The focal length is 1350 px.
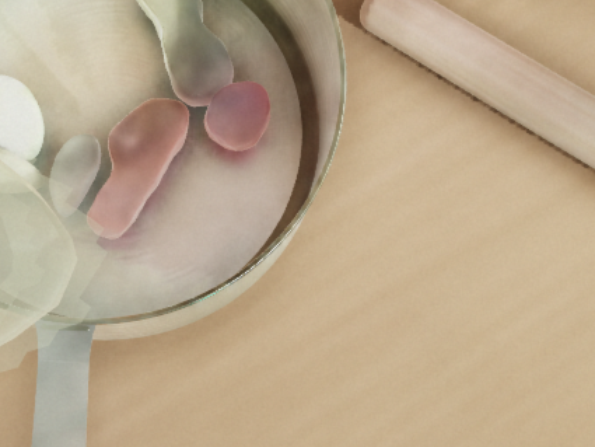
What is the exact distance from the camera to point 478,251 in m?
0.271

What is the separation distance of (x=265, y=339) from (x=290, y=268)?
0.049 ft

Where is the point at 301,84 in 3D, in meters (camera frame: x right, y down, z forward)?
(0.001, -0.028, 0.273)

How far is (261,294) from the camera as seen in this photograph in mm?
267

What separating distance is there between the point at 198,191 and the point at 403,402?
58mm

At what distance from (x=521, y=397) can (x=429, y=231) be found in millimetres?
37

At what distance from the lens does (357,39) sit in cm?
27.7

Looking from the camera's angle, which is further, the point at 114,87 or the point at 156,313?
the point at 114,87

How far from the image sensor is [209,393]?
0.263m

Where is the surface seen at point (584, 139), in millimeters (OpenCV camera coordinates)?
(56, -16, 266)

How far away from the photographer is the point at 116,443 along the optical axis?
0.259m

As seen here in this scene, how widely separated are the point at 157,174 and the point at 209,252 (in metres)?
0.019

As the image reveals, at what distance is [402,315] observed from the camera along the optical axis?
0.268m

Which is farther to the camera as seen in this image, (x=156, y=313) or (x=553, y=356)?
(x=553, y=356)

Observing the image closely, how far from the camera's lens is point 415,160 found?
27.4 centimetres

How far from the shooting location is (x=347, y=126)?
0.899 feet

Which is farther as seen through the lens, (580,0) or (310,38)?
(580,0)

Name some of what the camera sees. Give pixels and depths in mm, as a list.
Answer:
- wooden spoon [466, 56]: 267 mm
